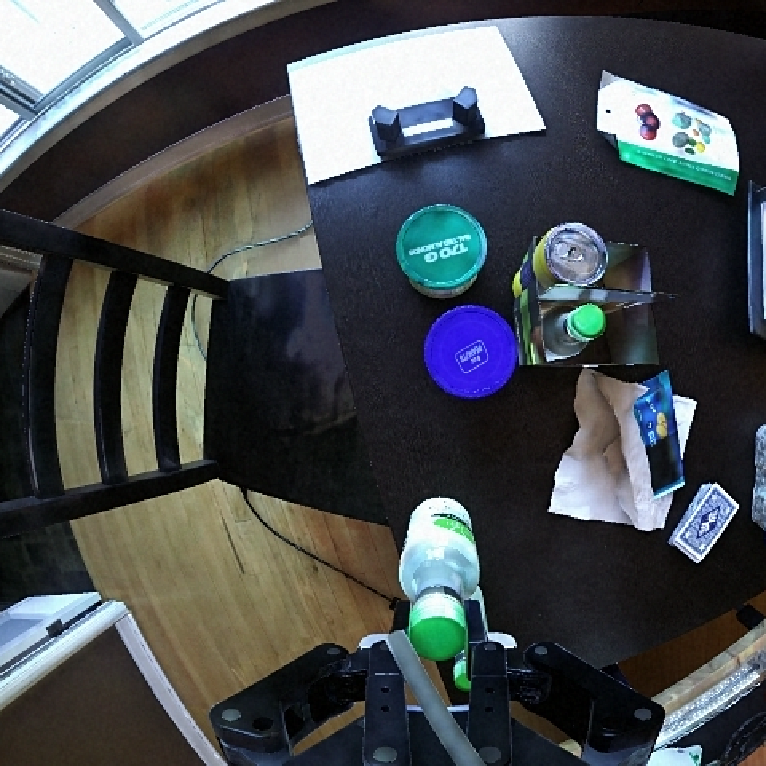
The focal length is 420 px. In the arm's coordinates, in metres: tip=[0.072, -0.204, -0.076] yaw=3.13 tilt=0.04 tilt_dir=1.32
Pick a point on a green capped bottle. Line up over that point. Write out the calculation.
Green capped bottle: at (454, 556)
Where the gripper would land: (438, 602)
Error right in the picture: about 0.009 m
Error up in the picture: about 0.014 m
Picture right, in the arm's axes = (cos(yaw), sin(yaw)) = (cos(3.13), sin(3.13)) = (-1.000, 0.012)
Picture up, in the arm's axes = (-sin(yaw), cos(yaw)) = (-0.012, -1.000)
Move = error right * picture right + error up * picture up = 0.009 * (-1.000, 0.012) + 0.014 * (-0.012, -1.000) = (-0.009, -0.014) m
Goal = tip + move = (0.072, -0.204) + (-0.009, -0.014) = (0.063, -0.218) m
Distance to move = sqrt((-0.009)^2 + (-0.014)^2) = 0.017 m
Lined up before moving (within 0.02 m)? 0.017 < 0.02, so yes
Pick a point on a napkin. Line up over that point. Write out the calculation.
Napkin: at (616, 468)
Where the gripper would land: (438, 602)
Error right in the picture: about 0.205 m
Error up in the picture: about 0.006 m
Picture right, in the arm's axes = (cos(yaw), sin(yaw)) = (cos(3.13), sin(3.13)) = (-1.000, 0.012)
Picture up, in the arm's axes = (-sin(yaw), cos(yaw)) = (-0.012, -1.000)
Move = error right * picture right + error up * picture up = 0.205 * (-1.000, 0.012) + 0.006 * (-0.012, -1.000) = (-0.205, -0.004) m
Goal = tip + move = (0.072, -0.204) + (-0.205, -0.004) = (-0.133, -0.208) m
Distance to move = sqrt((-0.205)^2 + (-0.004)^2) = 0.205 m
Lined up before moving (within 0.02 m)? 0.205 >= 0.02, so no
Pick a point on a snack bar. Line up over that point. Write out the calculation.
Snack bar: at (659, 404)
Where the gripper would land: (438, 602)
Error right in the picture: about 0.253 m
Error up in the picture: about 0.082 m
Picture right, in the arm's axes = (cos(yaw), sin(yaw)) = (cos(3.13), sin(3.13)) = (-1.000, 0.012)
Picture up, in the arm's axes = (-sin(yaw), cos(yaw)) = (-0.012, -1.000)
Move = error right * picture right + error up * picture up = 0.253 * (-1.000, 0.012) + 0.082 * (-0.012, -1.000) = (-0.254, -0.079) m
Goal = tip + move = (0.072, -0.204) + (-0.254, -0.079) = (-0.182, -0.283) m
Distance to move = sqrt((-0.254)^2 + (-0.079)^2) = 0.266 m
Lined up before moving (within 0.02 m)? 0.266 >= 0.02, so no
